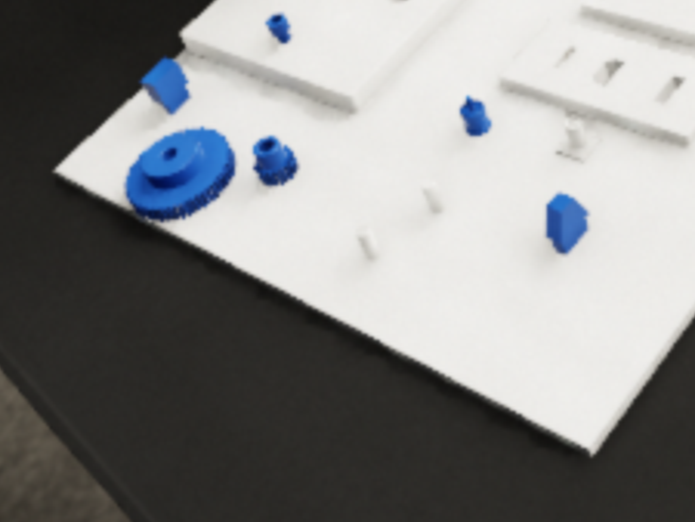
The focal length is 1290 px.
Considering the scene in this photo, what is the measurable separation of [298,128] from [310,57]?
46mm

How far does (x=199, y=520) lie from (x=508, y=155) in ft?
0.755

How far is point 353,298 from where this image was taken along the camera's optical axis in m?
0.619

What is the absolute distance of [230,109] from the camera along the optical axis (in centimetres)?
74.7

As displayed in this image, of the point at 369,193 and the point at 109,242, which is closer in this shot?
the point at 369,193

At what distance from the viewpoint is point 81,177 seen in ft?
2.464

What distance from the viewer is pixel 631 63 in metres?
0.648

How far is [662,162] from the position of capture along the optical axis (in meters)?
0.609

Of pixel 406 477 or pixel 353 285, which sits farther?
pixel 353 285

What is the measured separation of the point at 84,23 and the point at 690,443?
1.735 feet

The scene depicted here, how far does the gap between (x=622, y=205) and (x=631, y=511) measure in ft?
0.508

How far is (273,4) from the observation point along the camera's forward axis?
0.778m

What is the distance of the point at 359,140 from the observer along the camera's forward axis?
2.269 feet

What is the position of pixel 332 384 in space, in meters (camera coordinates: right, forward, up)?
(-0.007, 0.598, -0.056)

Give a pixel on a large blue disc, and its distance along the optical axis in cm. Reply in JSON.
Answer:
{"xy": [183, 165], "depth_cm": 69.4}

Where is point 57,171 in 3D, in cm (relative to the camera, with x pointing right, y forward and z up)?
(-16.9, 76.3, 5.3)

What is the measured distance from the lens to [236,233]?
26.64 inches

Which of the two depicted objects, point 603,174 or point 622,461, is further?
point 603,174
